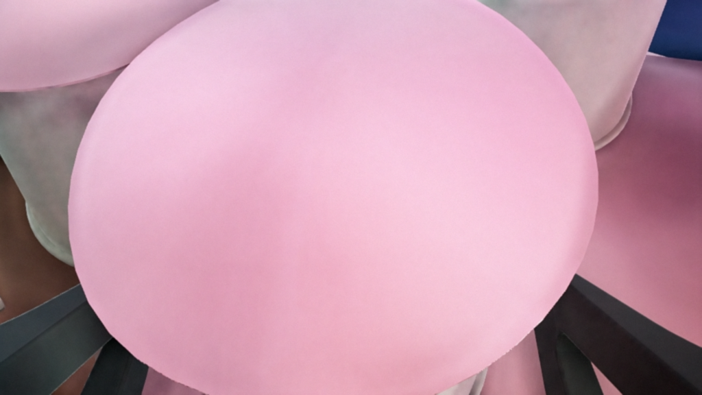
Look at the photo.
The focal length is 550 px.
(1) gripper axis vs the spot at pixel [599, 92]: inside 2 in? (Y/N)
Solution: N
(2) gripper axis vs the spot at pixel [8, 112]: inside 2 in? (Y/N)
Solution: N
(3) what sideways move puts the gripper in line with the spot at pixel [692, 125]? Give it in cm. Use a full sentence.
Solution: The lateral shift required before the jaws line up with the spot at pixel [692, 125] is 11.0 cm to the right.
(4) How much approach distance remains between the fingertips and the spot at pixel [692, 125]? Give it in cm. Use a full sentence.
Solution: Along the gripper's pointing direction, the spot at pixel [692, 125] lies ahead of the fingertips by 7.5 cm.
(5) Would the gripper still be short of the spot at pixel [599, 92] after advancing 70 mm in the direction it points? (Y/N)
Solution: N
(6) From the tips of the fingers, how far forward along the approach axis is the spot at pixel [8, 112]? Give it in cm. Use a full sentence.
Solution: For the fingertips to be even with the spot at pixel [8, 112], the arm must advance 1.3 cm.
